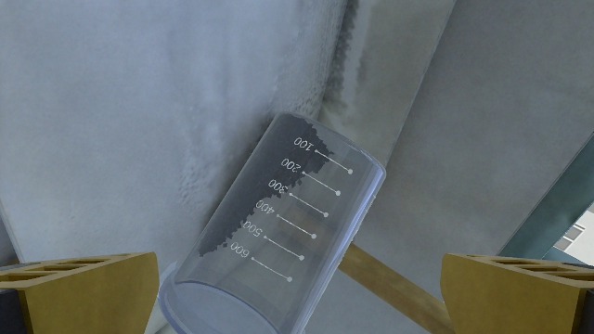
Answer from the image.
Can you tell how far the clear jar at (263, 290) is from the camera in mm?
198
Point (128, 11) and the clear jar at (263, 290): distance in mm?
148
Point (164, 152) and point (31, 203): which is further from the camera?
point (164, 152)
